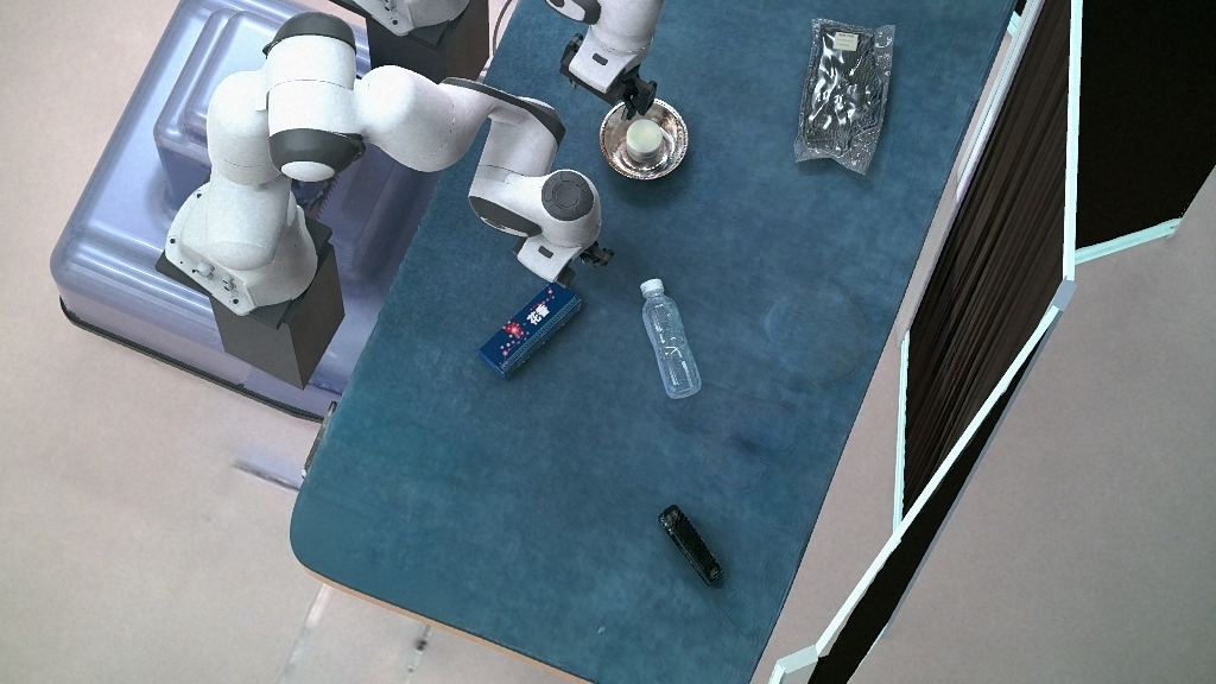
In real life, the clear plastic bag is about 0.22 m long.
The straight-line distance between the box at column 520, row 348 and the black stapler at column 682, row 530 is 0.36 m.
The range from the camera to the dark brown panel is 3.75 m.
